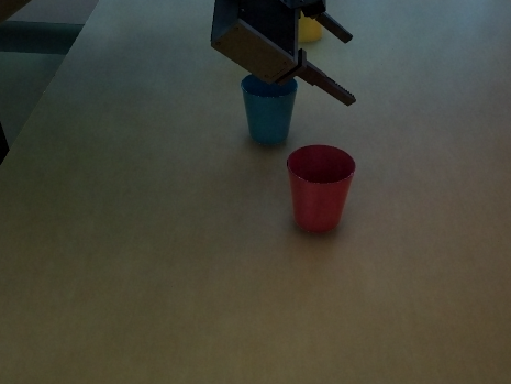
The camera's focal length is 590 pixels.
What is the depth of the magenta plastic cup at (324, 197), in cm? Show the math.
True span ≈ 10.0 cm
Edges: (318, 145), (329, 230)
Span in the image = √((329 − 318)² + (230 − 145)²) = 86 px
Distance = focal length × true span / span in the image = 590 × 10.0 / 86 = 68.6 cm
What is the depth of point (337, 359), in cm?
55.5
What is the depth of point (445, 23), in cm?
121.1
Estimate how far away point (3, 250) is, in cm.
64.5
